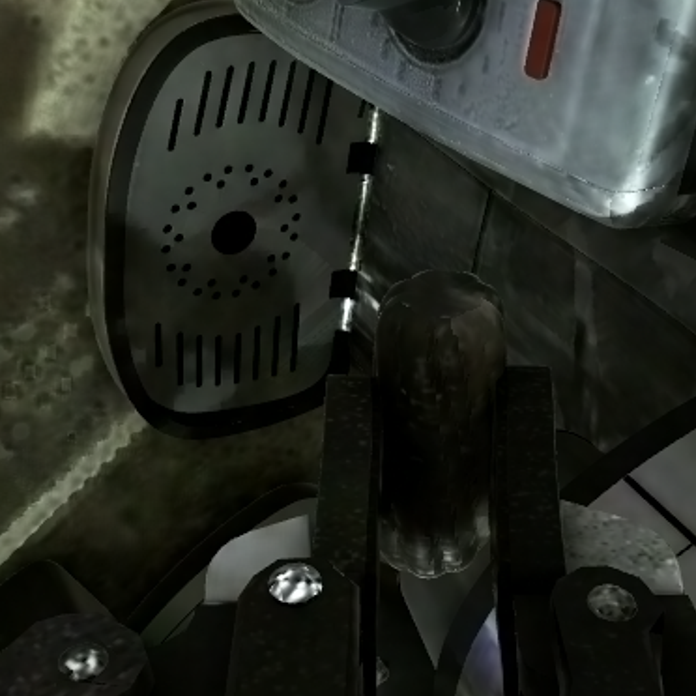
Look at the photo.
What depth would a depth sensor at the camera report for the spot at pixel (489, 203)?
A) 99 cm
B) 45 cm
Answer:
B
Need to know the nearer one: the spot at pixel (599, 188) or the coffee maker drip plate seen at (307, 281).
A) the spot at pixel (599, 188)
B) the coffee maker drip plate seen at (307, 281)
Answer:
A
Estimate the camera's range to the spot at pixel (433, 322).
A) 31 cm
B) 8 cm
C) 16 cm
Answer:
C
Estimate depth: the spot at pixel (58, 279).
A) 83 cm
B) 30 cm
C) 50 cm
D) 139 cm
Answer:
C
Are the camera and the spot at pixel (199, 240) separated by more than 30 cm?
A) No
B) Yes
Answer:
B
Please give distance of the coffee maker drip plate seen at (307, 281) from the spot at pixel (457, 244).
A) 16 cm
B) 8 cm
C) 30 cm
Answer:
B
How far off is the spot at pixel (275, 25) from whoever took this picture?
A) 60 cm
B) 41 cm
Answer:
B
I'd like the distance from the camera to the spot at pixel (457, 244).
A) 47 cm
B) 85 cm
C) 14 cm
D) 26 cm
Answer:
A
